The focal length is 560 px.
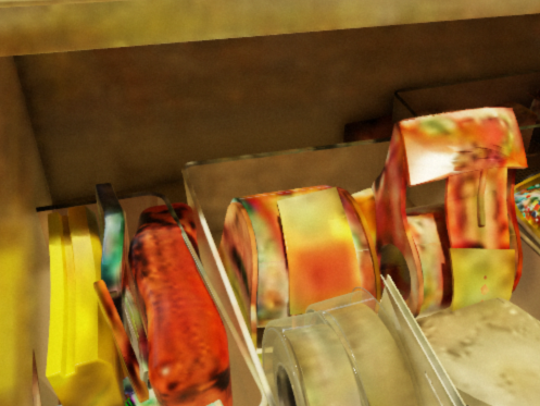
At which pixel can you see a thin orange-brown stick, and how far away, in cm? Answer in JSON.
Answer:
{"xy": [134, 369], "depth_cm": 21.9}

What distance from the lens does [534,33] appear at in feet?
1.315

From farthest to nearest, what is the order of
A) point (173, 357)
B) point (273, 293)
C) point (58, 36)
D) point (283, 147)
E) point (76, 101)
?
point (283, 147) > point (76, 101) > point (273, 293) > point (173, 357) > point (58, 36)

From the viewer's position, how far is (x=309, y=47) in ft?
1.157

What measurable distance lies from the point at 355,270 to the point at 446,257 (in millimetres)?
47

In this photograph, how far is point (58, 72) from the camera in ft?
1.034

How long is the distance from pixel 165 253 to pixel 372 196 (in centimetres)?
10.9

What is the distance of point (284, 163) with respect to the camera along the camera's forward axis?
0.331 m

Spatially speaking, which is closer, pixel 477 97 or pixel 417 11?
pixel 417 11

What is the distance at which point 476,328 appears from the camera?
24.2 cm

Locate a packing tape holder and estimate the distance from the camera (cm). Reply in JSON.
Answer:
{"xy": [471, 222], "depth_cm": 24.6}

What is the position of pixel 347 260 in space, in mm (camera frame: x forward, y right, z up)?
(242, 33, -25)

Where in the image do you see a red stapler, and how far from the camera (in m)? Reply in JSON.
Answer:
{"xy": [187, 342], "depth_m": 0.217}

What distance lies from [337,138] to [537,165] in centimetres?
15.0

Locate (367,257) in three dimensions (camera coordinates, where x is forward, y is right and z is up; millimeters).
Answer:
(254, 45, -25)

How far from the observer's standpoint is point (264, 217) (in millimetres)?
254

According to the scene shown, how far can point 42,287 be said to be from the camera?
26.4 cm

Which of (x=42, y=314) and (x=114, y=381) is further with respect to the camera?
(x=42, y=314)

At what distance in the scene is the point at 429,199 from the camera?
1.141 feet
